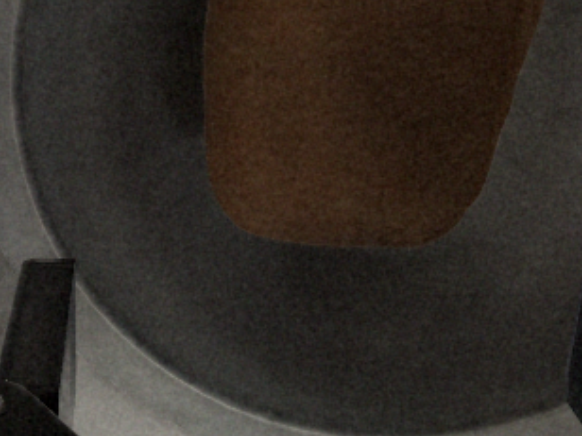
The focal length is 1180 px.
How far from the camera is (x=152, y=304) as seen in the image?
244 millimetres

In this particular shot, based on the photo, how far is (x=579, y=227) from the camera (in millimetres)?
265

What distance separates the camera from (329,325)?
266 millimetres

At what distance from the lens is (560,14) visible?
266 mm

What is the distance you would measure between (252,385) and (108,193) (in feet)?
0.166

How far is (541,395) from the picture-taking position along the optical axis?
0.246 m

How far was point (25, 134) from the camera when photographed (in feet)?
0.704

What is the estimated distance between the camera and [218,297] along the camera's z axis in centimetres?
25.9

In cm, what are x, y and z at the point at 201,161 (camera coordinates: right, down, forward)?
(-2.0, -1.3, 26.7)

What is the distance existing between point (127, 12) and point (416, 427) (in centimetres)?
10.5

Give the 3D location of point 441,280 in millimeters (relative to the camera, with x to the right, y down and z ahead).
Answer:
(34, 14, 273)

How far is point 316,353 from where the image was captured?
0.260 m

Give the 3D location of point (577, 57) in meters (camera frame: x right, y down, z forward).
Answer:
(0.062, -0.035, 0.267)

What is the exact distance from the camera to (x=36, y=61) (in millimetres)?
218
